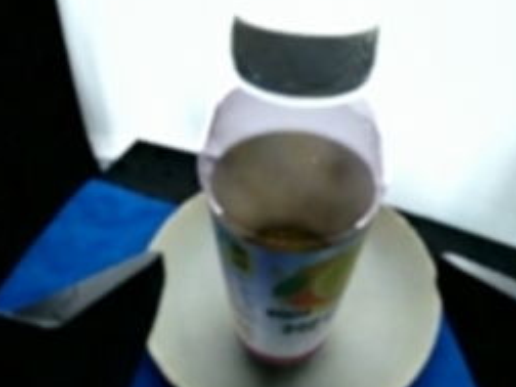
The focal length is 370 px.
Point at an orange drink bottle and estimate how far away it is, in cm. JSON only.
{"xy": [334, 168], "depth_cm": 9.7}
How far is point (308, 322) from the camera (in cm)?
16.6
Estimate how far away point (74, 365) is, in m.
0.061
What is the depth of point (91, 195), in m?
0.316
